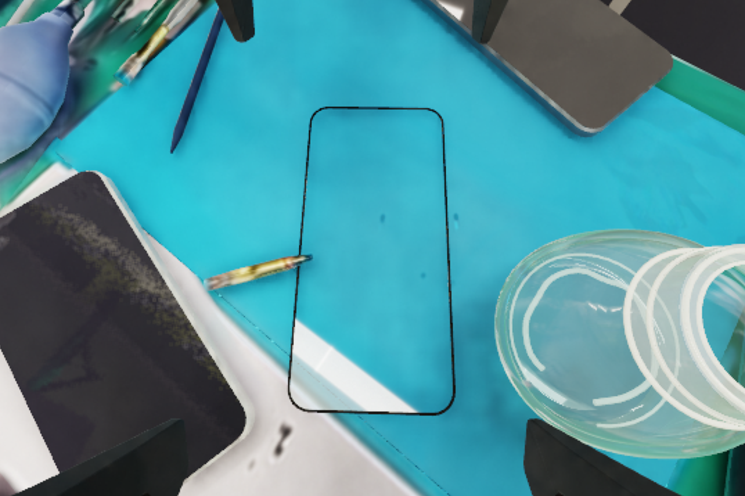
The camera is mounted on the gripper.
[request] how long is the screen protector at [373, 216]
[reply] 14.8 centimeters.
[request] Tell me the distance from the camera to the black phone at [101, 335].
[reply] 15.5 centimeters.
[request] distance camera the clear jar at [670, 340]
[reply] 8.4 centimeters.
